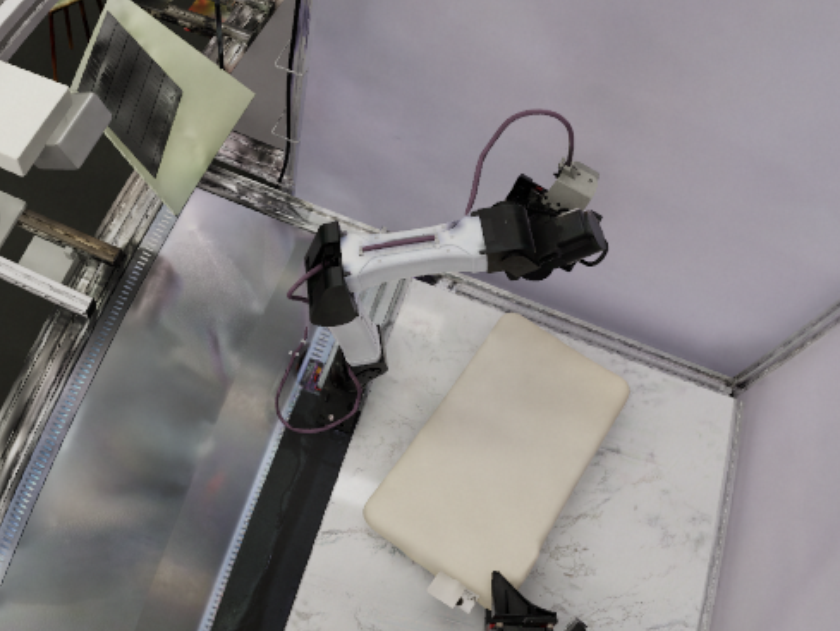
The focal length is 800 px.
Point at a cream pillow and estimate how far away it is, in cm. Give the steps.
Pixel: (457, 466)
Opposite edges: (427, 420), (561, 509)
Size in the image = sqrt((561 - 427)**2 + (509 - 420)**2) = 161 px
Real size ~ 27.0 cm
Distance = focal length * real size / size in the image = 800 * 27.0 / 161 = 134.2 cm
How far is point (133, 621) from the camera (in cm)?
107.1
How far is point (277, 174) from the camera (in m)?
1.525
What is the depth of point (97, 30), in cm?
110.9
